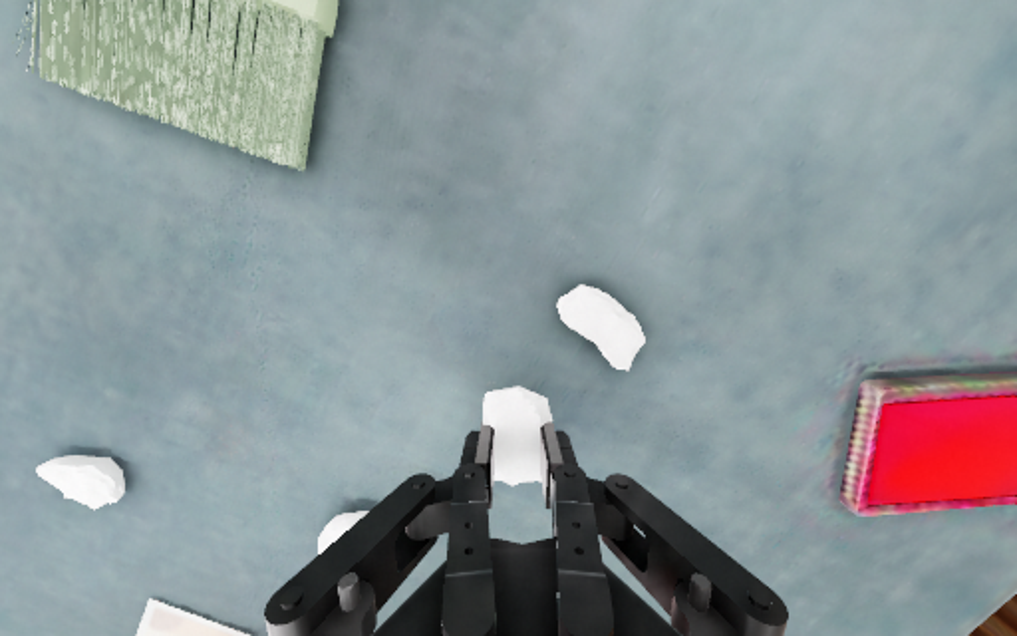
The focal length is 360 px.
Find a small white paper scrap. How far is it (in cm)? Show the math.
Position in the image: (74, 476)
Opposite edges: (80, 455), (80, 502)
Size in pixels = 502 - 455 = 47 px
Physical size ≈ 2.7 cm
Distance from the camera = focal length · physical size / size in pixels = 360 · 2.7 / 47 = 20.7 cm
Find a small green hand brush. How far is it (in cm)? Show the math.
Position in the image: (279, 104)
Opposite edges: (59, 85), (317, 85)
Size in pixels = 317 - 59 = 258 px
Physical size ≈ 11.7 cm
Distance from the camera = focal length · physical size / size in pixels = 360 · 11.7 / 258 = 16.3 cm
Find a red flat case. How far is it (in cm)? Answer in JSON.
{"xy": [934, 448], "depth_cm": 20.4}
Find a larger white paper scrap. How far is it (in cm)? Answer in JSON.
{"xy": [513, 450], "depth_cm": 17.3}
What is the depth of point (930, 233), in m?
0.188
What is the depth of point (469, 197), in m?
0.186
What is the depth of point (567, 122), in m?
0.177
